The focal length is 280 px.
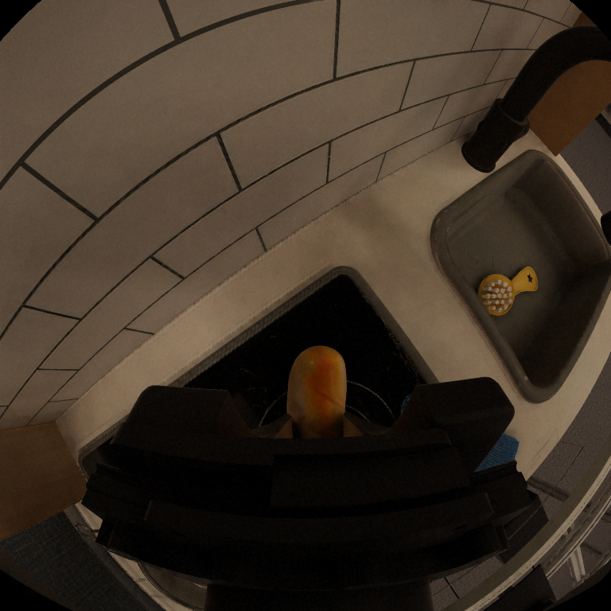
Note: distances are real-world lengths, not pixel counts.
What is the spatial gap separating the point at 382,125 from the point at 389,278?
0.098 meters

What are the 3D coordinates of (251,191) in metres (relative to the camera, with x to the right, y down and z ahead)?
(-0.025, -0.052, 0.118)

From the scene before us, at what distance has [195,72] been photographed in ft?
0.169

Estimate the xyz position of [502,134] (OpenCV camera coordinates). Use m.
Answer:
(0.153, -0.133, 0.149)

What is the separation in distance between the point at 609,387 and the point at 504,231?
56.48 inches

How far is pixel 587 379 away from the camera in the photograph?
16.0cm

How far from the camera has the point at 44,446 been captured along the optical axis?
0.442 feet

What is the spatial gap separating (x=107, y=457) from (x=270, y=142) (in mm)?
237

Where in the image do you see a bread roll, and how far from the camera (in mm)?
(305, 395), 138 mm

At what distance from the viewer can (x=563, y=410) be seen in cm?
15.7

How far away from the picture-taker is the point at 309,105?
88mm

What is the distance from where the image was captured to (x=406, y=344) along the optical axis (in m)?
0.168

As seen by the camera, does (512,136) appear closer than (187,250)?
No

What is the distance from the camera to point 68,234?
2.60 inches

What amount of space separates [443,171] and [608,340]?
9.97 inches

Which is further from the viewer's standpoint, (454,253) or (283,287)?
(454,253)

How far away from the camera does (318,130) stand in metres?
0.105

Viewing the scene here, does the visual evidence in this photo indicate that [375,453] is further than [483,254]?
No

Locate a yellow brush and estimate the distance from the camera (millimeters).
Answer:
(500,290), 219 millimeters
